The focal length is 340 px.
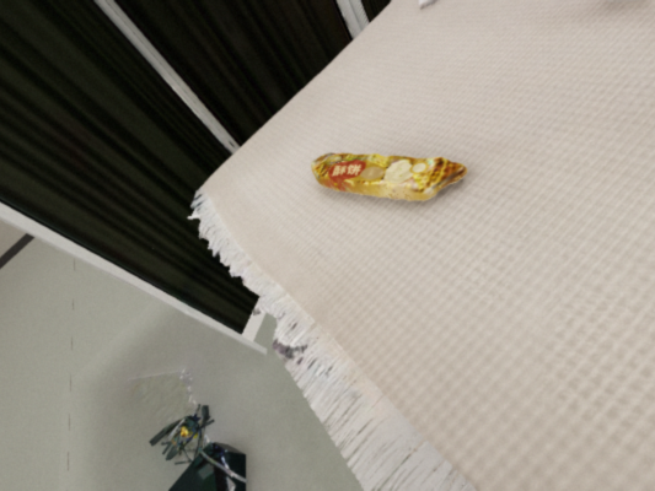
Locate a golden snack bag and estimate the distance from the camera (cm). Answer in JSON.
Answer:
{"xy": [411, 176], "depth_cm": 36.6}

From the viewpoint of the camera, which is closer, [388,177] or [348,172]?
[388,177]

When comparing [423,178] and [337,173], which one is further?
[337,173]

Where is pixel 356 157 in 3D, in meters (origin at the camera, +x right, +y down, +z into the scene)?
(0.038, -0.112, 0.432)

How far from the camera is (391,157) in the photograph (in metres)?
0.400

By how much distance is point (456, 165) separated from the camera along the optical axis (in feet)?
1.161

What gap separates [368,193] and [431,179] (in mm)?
88

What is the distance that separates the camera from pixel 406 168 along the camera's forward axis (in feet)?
1.242

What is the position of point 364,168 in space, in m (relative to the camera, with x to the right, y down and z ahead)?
(0.045, -0.094, 0.415)

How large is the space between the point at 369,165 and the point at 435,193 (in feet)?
0.292

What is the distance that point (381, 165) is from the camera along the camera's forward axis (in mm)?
401

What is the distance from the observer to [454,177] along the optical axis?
1.181 ft

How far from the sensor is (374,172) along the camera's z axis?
0.401 m

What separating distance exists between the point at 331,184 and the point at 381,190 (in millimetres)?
82

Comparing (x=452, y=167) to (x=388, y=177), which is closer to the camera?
(x=452, y=167)

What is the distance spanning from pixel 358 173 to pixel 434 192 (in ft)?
0.318

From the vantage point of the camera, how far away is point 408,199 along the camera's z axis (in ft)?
1.269

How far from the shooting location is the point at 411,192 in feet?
1.211
